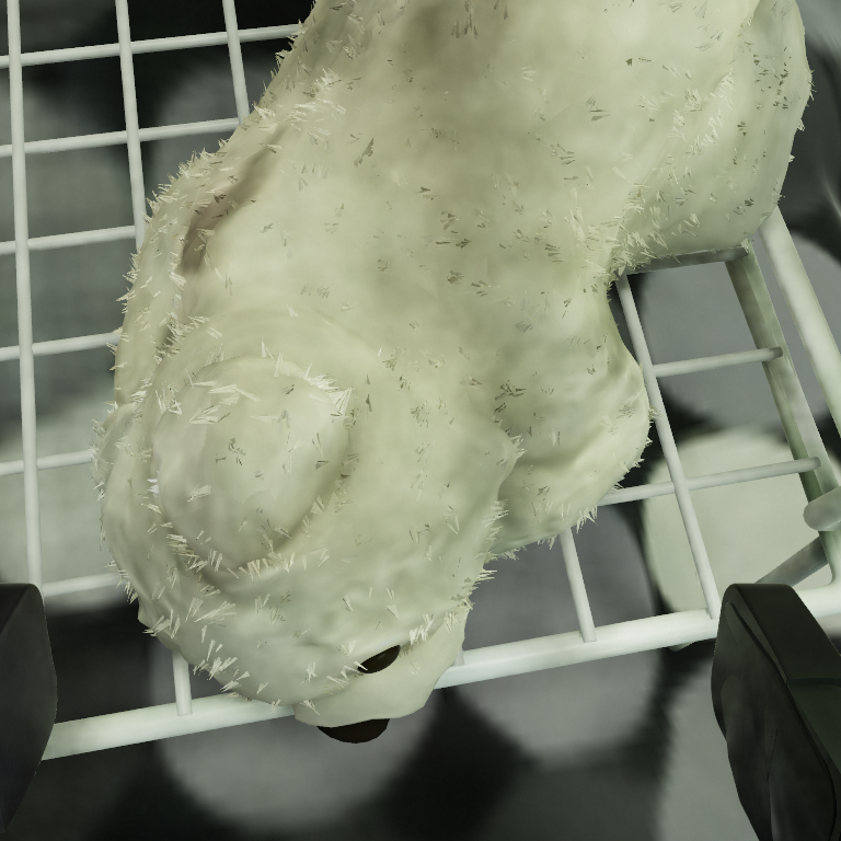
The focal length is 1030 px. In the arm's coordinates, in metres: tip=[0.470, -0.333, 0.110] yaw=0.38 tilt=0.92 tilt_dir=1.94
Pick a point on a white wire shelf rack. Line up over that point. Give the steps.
White wire shelf rack: pixel (14, 56)
Spot straight below the gripper: (383, 665)
Offset right in the image ≈ -0.091 m
Offset up in the image ≈ 0.148 m
Image right, in the arm's axes = (cos(yaw), sin(yaw)) = (cos(0.38), sin(0.38)) = (0.929, 0.371)
Image up, in the arm's axes = (-sin(yaw), cos(yaw)) = (-0.371, 0.929)
Move = offset right × image right + offset up × image up = -0.091 × (0.929, 0.371) + 0.148 × (-0.371, 0.929) = (-0.139, 0.104) m
Goal = tip + move = (0.470, -0.333) + (-0.139, 0.104) = (0.331, -0.229) m
Distance to move = √((-0.139)² + 0.104²) = 0.174 m
Already lined up (within 0.02 m)? 0.174 ≥ 0.02, so no
